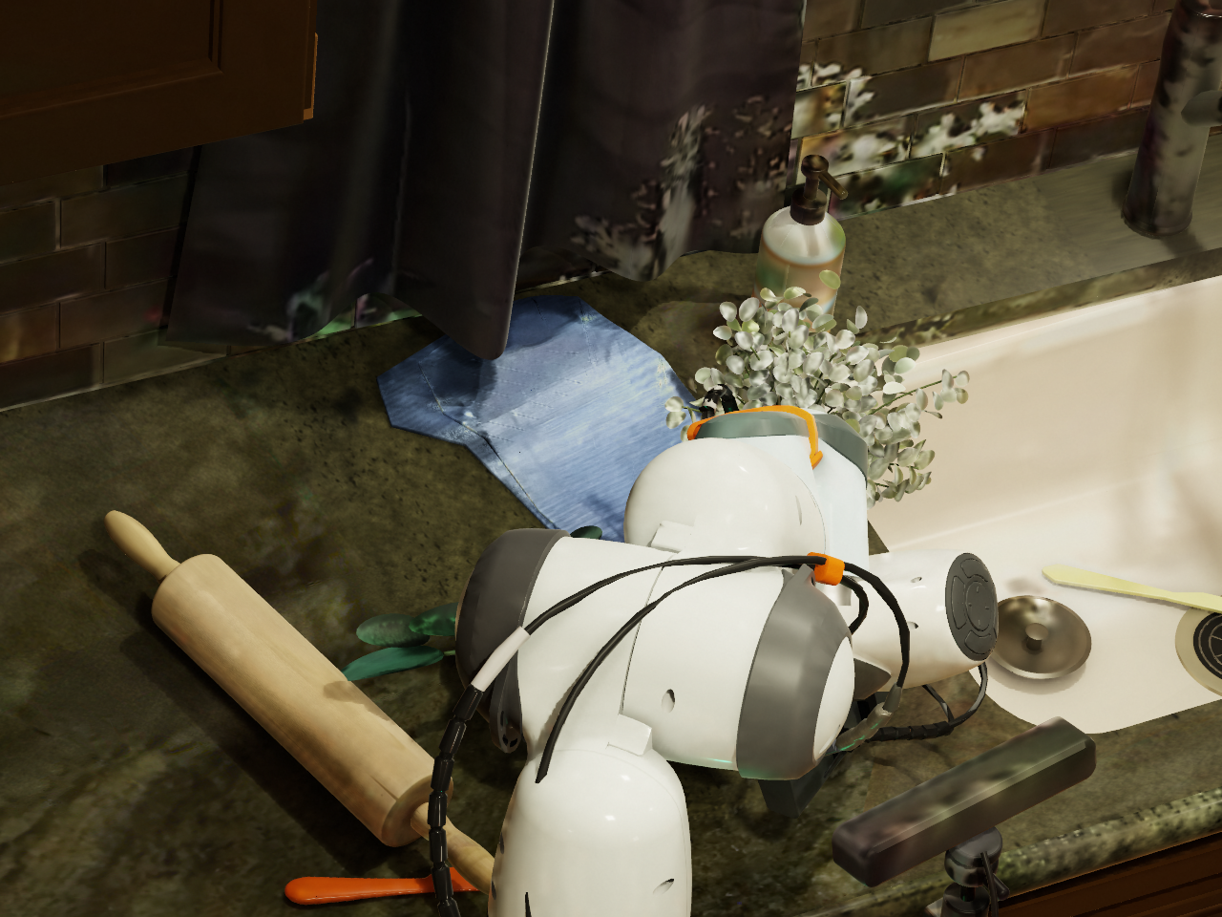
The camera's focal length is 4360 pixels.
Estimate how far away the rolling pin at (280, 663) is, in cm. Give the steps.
True span ≈ 6.4 cm
Edges: (240, 705), (305, 638)
Span in pixels = √((305 − 240)² + (705 − 638)²) = 93 px
Depth = focal length × true span ÷ span in pixels = 4360 × 6.4 ÷ 93 = 300.0 cm
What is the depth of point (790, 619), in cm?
231.4
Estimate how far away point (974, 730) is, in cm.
304.9
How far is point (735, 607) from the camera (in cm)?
231.9
